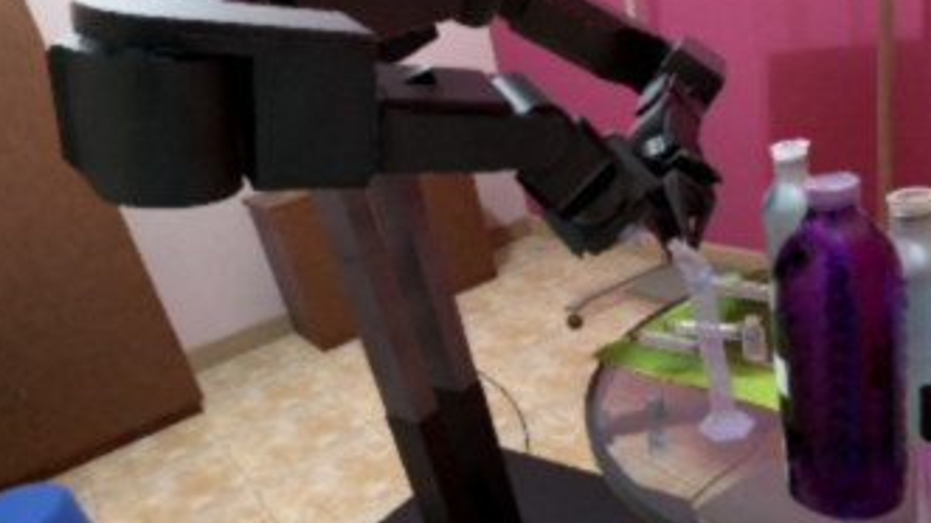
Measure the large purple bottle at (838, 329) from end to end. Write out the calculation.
Actual span ≈ 25.9 cm
Edges: (838, 172), (838, 520)
Span in the image = 520 − 172 = 348 px
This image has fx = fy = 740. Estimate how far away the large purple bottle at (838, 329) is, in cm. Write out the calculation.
Distance = focal length × actual span ÷ span in the image = 740 × 25.9 ÷ 348 = 55.1 cm
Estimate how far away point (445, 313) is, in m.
1.146
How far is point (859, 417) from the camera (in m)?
0.526
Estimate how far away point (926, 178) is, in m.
2.162
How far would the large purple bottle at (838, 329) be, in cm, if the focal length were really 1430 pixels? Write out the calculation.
Distance = focal length × actual span ÷ span in the image = 1430 × 25.9 ÷ 348 = 106.4 cm
